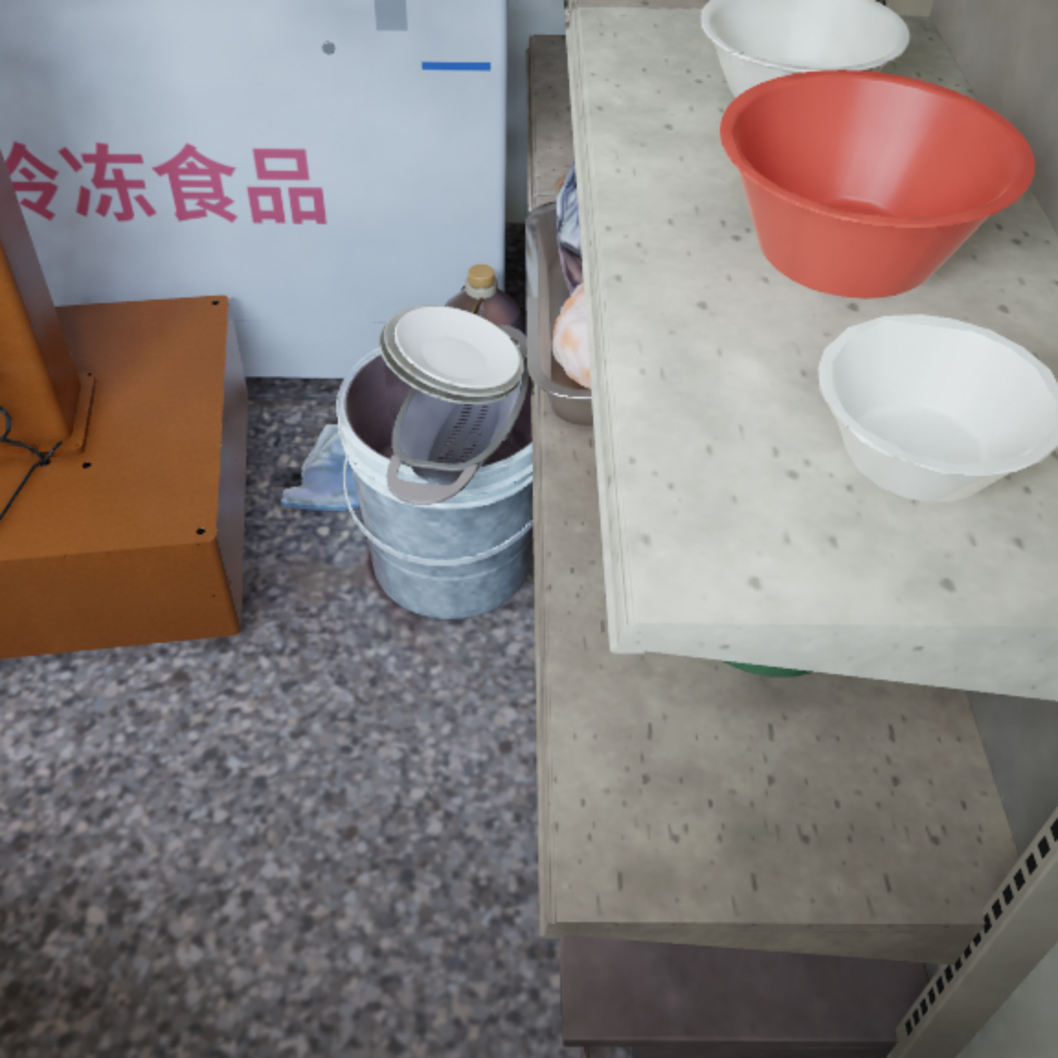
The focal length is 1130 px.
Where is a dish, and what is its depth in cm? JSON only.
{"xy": [454, 349], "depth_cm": 156.6}
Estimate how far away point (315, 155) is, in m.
1.746
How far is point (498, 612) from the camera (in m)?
1.762
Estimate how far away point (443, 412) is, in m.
1.583
